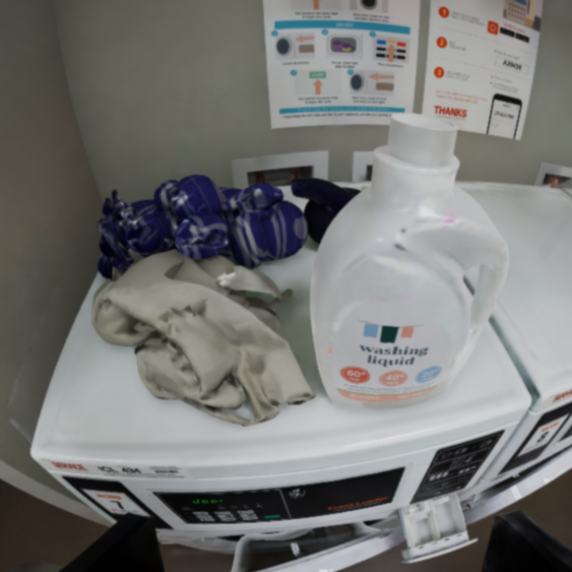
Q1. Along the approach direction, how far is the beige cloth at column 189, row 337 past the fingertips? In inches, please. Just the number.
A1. 9.8

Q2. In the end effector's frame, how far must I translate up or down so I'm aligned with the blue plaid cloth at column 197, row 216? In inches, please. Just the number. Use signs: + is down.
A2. -8.9

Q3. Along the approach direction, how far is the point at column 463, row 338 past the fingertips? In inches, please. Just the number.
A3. 7.8

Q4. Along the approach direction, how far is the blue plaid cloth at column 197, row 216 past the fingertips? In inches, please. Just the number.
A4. 13.0

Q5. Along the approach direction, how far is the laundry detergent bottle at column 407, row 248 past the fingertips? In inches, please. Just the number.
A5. 4.8

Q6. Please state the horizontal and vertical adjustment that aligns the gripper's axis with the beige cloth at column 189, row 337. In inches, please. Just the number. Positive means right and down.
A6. -5.3, -2.3

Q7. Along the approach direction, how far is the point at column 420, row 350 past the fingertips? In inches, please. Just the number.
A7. 7.8

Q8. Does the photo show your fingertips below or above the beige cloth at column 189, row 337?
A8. below

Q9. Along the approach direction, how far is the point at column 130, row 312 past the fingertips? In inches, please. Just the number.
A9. 9.7

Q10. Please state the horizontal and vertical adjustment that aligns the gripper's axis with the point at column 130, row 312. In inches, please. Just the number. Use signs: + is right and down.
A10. -8.3, -3.3

